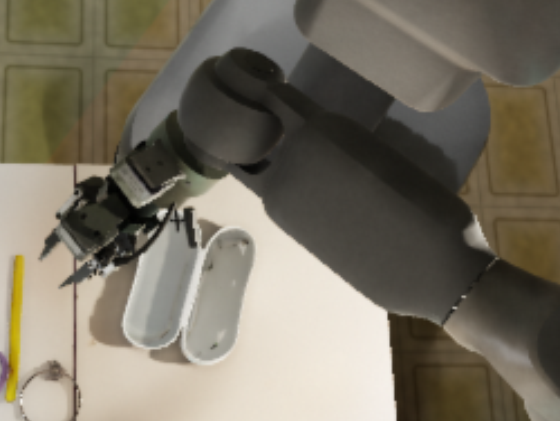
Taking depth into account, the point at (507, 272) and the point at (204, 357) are 0.436 m apart.
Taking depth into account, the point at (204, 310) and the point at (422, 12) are 0.410 m apart.
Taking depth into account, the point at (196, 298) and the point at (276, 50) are 0.771 m apart.
